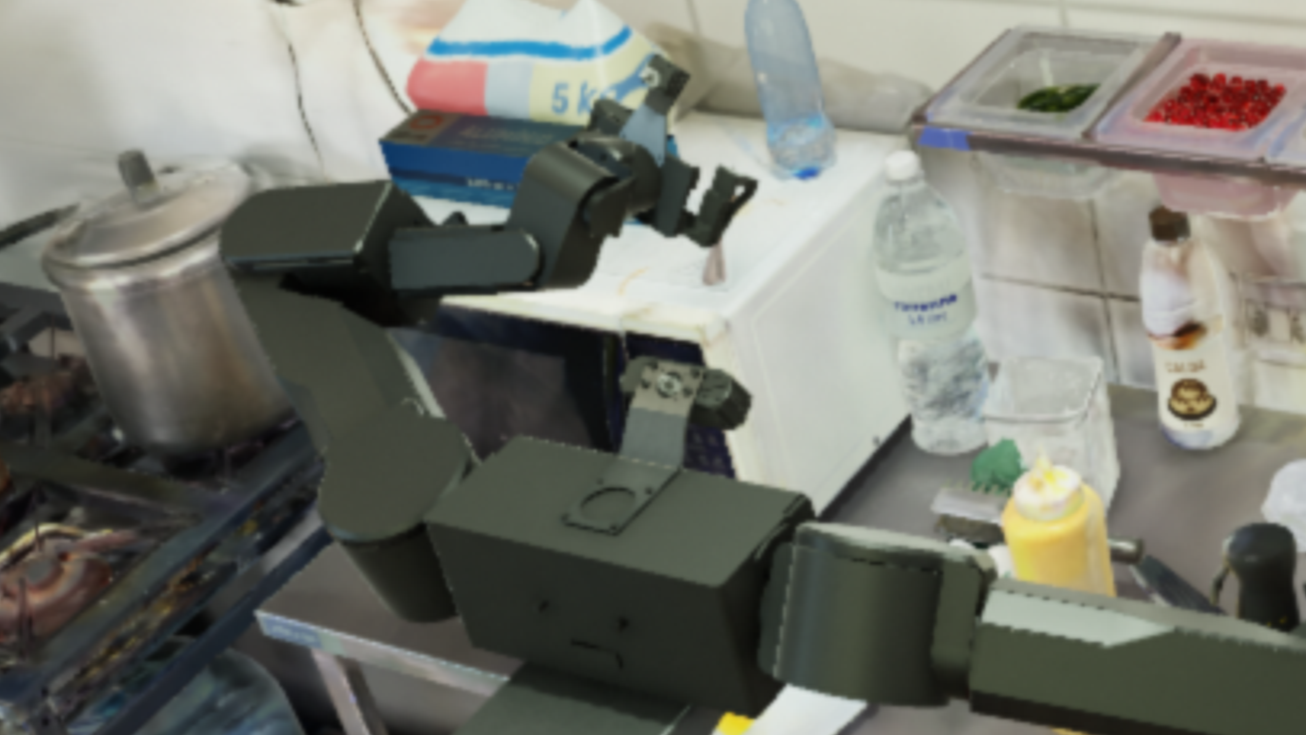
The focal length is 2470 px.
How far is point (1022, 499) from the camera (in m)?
2.036
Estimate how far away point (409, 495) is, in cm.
178.5
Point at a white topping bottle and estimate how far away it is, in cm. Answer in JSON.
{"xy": [1179, 332], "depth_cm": 240.0}
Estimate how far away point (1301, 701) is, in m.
1.566
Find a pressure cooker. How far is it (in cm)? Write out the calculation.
Location: (152, 245)
Edge pixels: (41, 214), (184, 452)
Size in pixels = sqrt((184 - 41)**2 + (452 - 214)**2) = 278 px
Actual size ~ 32.2 cm
Depth = focal length * actual size / size in pixels = 2470 * 32.2 / 278 = 286.1 cm
